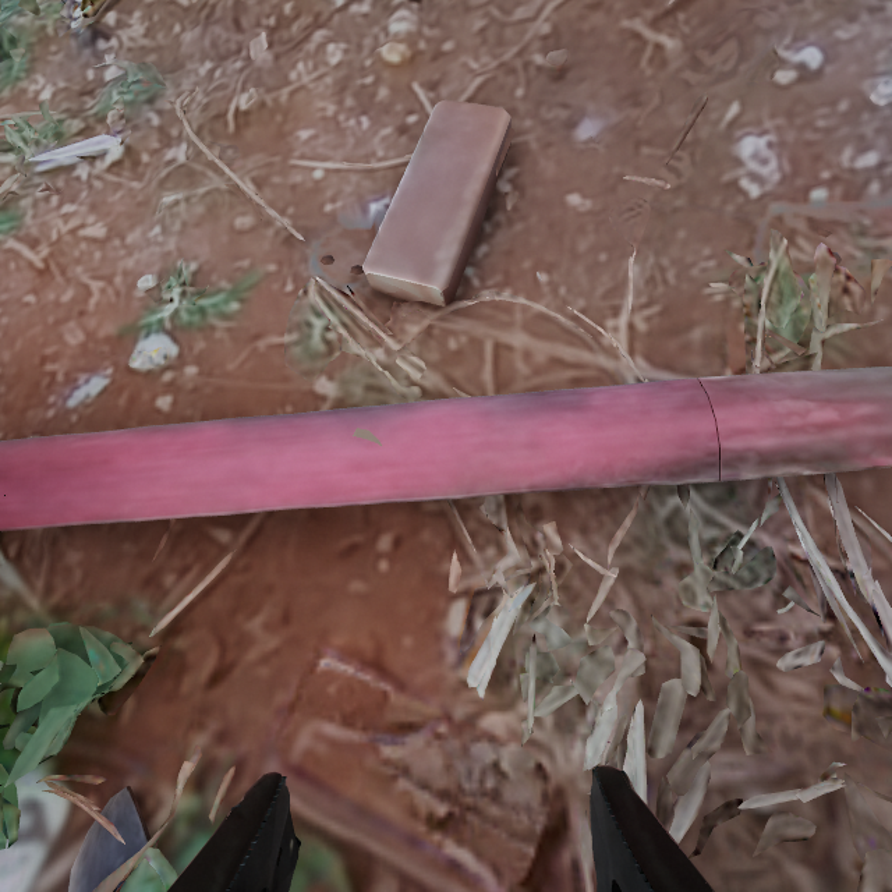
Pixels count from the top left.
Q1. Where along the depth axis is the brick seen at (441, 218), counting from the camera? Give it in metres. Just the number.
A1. 0.251

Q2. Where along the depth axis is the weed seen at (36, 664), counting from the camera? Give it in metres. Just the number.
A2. 0.193

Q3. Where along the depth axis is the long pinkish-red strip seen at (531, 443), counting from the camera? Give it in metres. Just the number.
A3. 0.189

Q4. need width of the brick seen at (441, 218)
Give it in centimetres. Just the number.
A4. 4.7

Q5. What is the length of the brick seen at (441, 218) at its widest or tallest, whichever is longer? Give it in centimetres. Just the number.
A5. 11.1

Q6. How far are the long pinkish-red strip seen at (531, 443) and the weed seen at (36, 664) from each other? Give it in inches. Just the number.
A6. 8.1

